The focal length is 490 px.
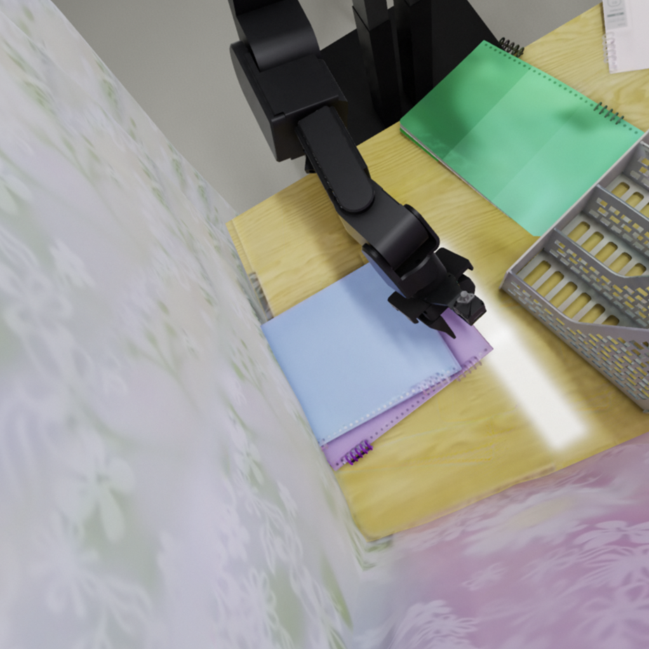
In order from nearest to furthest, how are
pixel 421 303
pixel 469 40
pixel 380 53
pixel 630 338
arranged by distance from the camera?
pixel 630 338 < pixel 421 303 < pixel 380 53 < pixel 469 40

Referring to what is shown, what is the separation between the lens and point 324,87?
60.5 cm

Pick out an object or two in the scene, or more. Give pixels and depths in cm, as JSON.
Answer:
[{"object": "purple spiral binder", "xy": [348, 445], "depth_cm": 72.4}, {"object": "green spiral binder", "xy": [543, 120], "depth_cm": 74.4}, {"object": "grey file organizer", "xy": [628, 167], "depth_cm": 68.5}, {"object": "light blue spiral binder", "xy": [379, 364], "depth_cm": 73.0}]

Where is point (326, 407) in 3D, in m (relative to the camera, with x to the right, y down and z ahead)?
(0.004, 0.126, 0.735)

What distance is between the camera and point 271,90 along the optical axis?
1.986ft

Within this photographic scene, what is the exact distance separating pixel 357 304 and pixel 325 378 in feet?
0.41

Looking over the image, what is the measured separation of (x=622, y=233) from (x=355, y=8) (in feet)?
2.42

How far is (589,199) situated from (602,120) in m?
0.15

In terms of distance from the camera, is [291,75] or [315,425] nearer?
[291,75]

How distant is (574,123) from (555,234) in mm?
215

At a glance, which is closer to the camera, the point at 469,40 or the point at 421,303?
the point at 421,303

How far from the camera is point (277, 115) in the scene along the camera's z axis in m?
0.60

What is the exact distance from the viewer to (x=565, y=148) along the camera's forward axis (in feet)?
2.40

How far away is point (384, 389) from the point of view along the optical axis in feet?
2.36

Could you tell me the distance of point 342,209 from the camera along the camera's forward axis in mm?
572

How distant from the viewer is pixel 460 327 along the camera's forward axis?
0.72m

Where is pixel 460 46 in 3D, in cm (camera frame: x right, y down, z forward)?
(37.7, -76.9, 134.5)

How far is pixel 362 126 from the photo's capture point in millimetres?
1367
